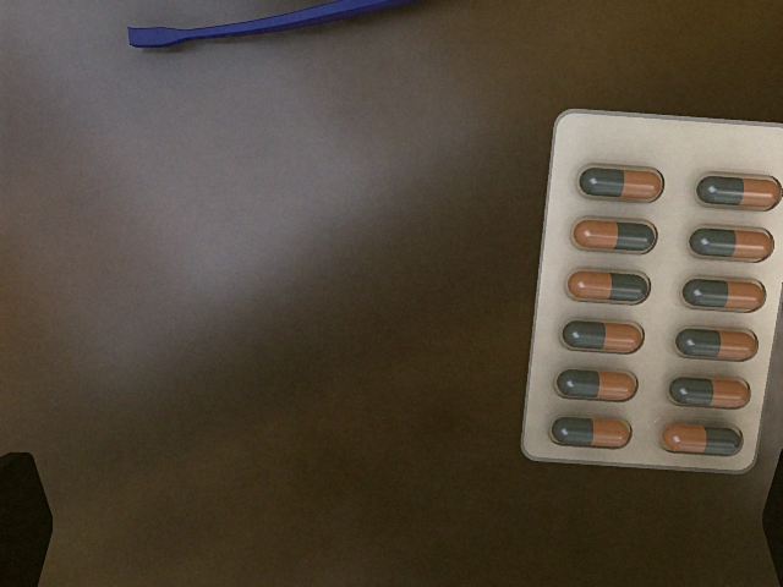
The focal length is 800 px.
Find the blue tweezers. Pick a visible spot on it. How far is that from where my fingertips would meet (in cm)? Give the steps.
Where the fingertips would meet: at (403, 484), depth ≈ 11.0 cm
Blue tweezers: at (285, 22), depth ≈ 17.1 cm
Ahead = object depth − fingertip depth = 17.1 − 11.0 = 6.1 cm
Right of the fingertips ≈ -2.4 cm
Down from the fingertips ≈ -8.4 cm
Total distance = √(ahead² + right² + down²) = √(6.1² + (-2.4)² + (-8.4)²) = 10.7 cm
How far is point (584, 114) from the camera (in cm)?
18.3
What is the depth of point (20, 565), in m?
0.104
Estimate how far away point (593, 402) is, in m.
0.196
